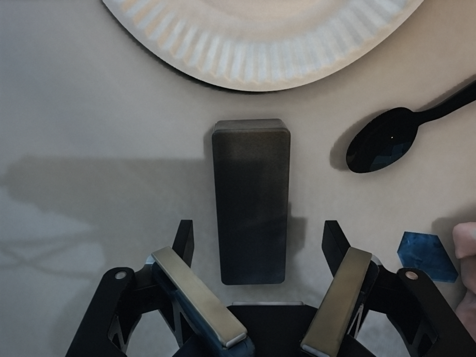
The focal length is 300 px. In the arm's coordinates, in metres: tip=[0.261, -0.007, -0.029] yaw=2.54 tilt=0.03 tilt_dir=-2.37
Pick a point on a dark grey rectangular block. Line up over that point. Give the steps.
Dark grey rectangular block: at (250, 221)
Where the gripper would land: (255, 210)
Error right in the picture ≈ -0.003 m
Error up in the picture ≈ -0.009 m
Picture right, in the arm's axes = (cos(yaw), sin(yaw)) = (cos(2.54), sin(2.54)) = (-0.824, 0.566)
Picture up, in the arm's axes = (-sin(yaw), cos(yaw)) = (-0.566, -0.824)
Move = error right × picture right + error up × picture up = -0.003 × (-0.824, 0.566) + (-0.009) × (-0.566, -0.824) = (0.008, 0.006) m
Goal = tip + move = (0.261, -0.007) + (0.008, 0.006) = (0.269, -0.001) m
Length of the move = √(0.008² + 0.006²) = 0.010 m
Already lined up (within 0.02 m)? 0.010 < 0.02, so yes
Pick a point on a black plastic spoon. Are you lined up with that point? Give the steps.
Black plastic spoon: at (368, 148)
Where the gripper would land: (255, 210)
Error right in the picture ≈ 0.083 m
Error up in the picture ≈ 0.038 m
Picture right, in the arm's axes = (cos(yaw), sin(yaw)) = (cos(2.54), sin(2.54)) = (-0.824, 0.566)
Picture up, in the arm's axes = (-sin(yaw), cos(yaw)) = (-0.566, -0.824)
Move = error right × picture right + error up × picture up = 0.083 × (-0.824, 0.566) + 0.038 × (-0.566, -0.824) = (-0.090, 0.016) m
Goal = tip + move = (0.261, -0.007) + (-0.090, 0.016) = (0.171, 0.009) m
Length of the move = √((-0.090)² + 0.016²) = 0.091 m
Lined up (within 0.02 m)? 0.091 ≥ 0.02, so no
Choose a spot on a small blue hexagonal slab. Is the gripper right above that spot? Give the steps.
Small blue hexagonal slab: at (430, 257)
Where the gripper would land: (255, 210)
Error right in the picture ≈ 0.159 m
Error up in the picture ≈ -0.064 m
Picture right, in the arm's axes = (cos(yaw), sin(yaw)) = (cos(2.54), sin(2.54)) = (-0.824, 0.566)
Picture up, in the arm's axes = (-sin(yaw), cos(yaw)) = (-0.566, -0.824)
Move = error right × picture right + error up × picture up = 0.159 × (-0.824, 0.566) + (-0.064) × (-0.566, -0.824) = (-0.095, 0.143) m
Goal = tip + move = (0.261, -0.007) + (-0.095, 0.143) = (0.166, 0.136) m
Length of the move = √((-0.095)² + 0.143²) = 0.172 m
Lined up (within 0.02 m)? 0.172 ≥ 0.02, so no
